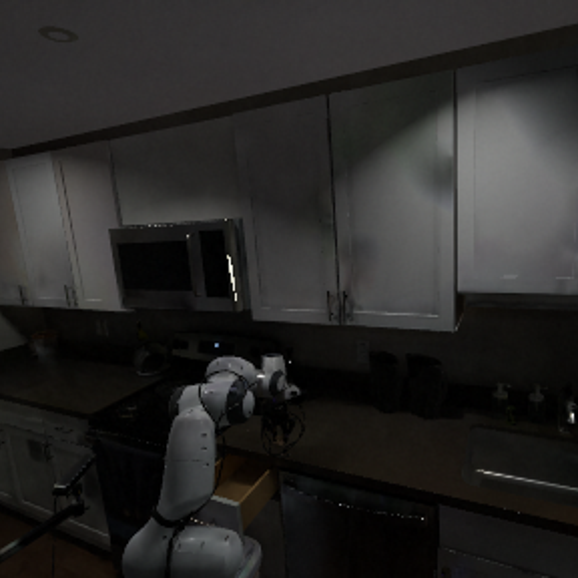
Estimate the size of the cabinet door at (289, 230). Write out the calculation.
Real span ≈ 91.4 cm
Edge pixels: (279, 104), (297, 322)
Apparent span = √((297 - 279)² + (322 - 104)²) = 219 px
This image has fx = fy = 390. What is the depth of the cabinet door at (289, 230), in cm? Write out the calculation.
Depth = focal length × real span / apparent span = 390 × 91.4 / 219 = 162.8 cm
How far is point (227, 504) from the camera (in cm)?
134.8
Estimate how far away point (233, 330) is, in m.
2.314
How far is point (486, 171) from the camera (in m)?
1.337
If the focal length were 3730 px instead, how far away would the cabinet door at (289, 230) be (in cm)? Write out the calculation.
Depth = focal length × real span / apparent span = 3730 × 91.4 / 219 = 1556.7 cm
